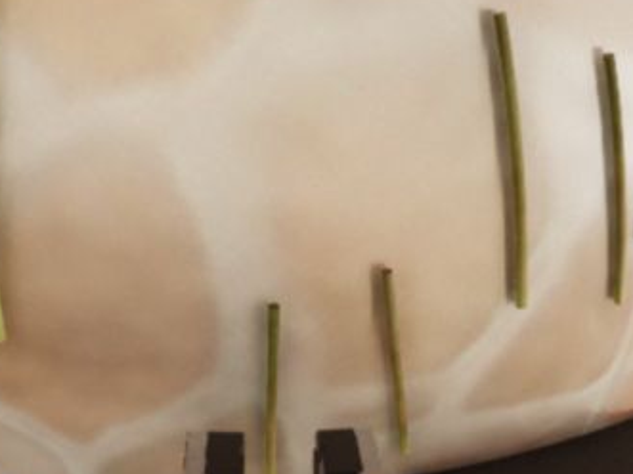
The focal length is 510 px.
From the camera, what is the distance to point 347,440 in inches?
4.85

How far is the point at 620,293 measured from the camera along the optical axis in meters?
0.16

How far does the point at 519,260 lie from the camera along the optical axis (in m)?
0.14

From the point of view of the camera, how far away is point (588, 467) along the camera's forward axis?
0.611 ft

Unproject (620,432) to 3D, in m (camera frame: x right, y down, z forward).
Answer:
(0.143, 0.093, 0.198)

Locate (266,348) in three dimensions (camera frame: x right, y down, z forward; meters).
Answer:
(-0.014, 0.033, 0.148)

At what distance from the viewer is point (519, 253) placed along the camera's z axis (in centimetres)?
14.1

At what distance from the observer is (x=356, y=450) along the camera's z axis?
12.0cm

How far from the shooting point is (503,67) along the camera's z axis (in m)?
0.11

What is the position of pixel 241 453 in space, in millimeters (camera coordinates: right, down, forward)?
(-17, 54, 117)

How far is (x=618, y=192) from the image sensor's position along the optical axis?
0.447ft

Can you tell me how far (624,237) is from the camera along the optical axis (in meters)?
0.14
